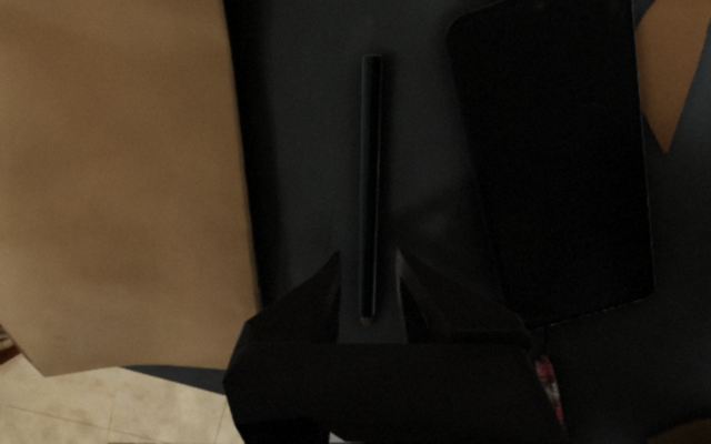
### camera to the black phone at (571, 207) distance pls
roughly 169 mm

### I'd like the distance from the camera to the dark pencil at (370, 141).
roughly 161 mm

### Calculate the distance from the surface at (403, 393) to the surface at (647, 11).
roughly 196 mm

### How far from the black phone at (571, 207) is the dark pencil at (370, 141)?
roughly 106 mm

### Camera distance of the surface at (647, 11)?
roughly 151 mm

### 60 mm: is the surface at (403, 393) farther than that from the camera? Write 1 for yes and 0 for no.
1

